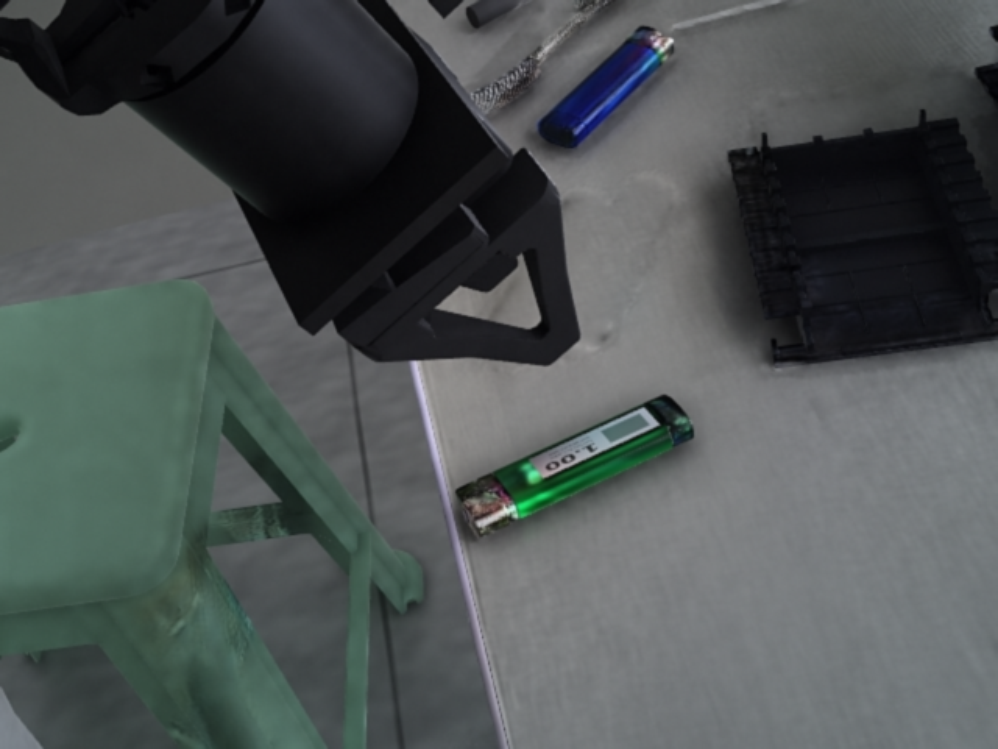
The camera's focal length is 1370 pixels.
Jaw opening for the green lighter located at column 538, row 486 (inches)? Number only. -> 0.8
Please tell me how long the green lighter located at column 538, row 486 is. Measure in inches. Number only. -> 3.4
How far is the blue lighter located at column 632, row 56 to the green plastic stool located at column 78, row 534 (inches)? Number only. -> 18.5
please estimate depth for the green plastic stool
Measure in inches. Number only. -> 34.1
